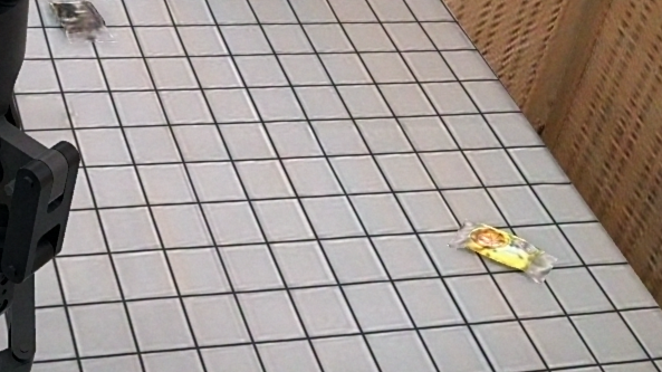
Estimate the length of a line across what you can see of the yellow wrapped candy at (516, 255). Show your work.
Actual size ≈ 7.1 cm
Endpoints: (457, 231), (550, 269)
Size in the image = √((550 − 457)² + (269 − 231)²) = 100 px
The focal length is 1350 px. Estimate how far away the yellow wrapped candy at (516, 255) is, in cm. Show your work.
Depth = focal length × actual size / size in the image = 1350 × 7.1 / 100 = 95.8 cm
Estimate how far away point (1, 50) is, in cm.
49.9
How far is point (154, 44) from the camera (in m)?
1.136
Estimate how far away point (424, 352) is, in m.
0.886
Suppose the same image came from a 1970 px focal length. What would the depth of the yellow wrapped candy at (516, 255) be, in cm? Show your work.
Depth = focal length × actual size / size in the image = 1970 × 7.1 / 100 = 139.9 cm
